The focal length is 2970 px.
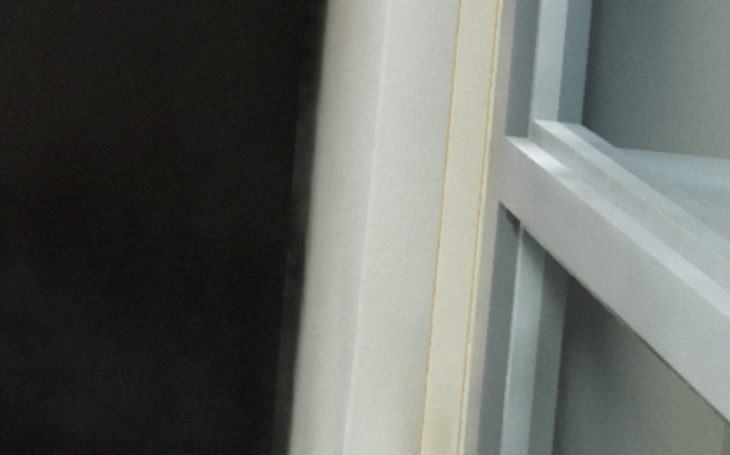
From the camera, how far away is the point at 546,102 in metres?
2.23

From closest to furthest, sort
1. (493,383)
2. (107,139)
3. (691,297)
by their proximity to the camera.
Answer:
(691,297)
(493,383)
(107,139)

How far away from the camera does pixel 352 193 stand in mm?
2452

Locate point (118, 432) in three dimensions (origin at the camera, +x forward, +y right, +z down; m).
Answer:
(2.779, -0.231, 0.192)

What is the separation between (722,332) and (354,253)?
0.92 meters

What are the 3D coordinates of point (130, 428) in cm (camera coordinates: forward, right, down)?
(277.9, -22.0, 18.8)

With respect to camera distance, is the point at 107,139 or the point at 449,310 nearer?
the point at 449,310

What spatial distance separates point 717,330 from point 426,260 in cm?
84.5

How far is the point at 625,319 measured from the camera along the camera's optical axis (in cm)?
174.4

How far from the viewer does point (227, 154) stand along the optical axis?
2751 millimetres

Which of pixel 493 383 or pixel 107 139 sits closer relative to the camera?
pixel 493 383

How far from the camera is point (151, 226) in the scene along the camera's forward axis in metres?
2.75

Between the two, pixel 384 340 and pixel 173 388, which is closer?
pixel 384 340

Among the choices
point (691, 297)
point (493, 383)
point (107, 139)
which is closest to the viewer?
point (691, 297)

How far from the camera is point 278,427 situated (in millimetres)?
2973

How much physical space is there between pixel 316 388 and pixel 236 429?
194mm

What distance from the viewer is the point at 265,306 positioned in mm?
2776

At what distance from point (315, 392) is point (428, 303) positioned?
306 mm

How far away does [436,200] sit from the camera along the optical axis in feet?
7.67

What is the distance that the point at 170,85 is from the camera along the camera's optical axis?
2735 millimetres

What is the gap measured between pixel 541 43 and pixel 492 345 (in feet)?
0.77

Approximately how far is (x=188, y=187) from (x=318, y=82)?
0.18 m

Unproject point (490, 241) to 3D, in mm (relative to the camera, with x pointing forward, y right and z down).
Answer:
(2275, 96, 11)
